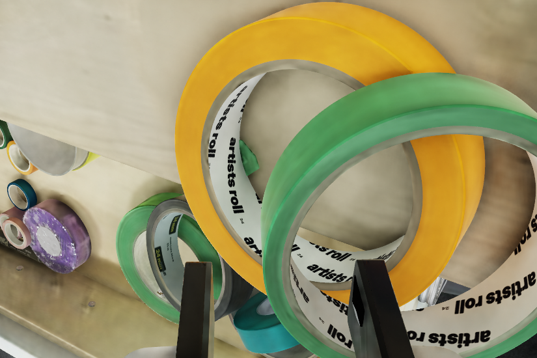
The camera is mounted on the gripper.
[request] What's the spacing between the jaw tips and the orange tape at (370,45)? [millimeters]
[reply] 72
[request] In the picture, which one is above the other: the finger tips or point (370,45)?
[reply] point (370,45)
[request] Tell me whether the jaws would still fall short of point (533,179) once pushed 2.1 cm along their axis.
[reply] yes
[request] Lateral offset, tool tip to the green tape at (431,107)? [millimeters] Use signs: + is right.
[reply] 34
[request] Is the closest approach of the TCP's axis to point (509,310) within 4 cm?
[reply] no
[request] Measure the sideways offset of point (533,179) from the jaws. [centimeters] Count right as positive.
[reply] 8
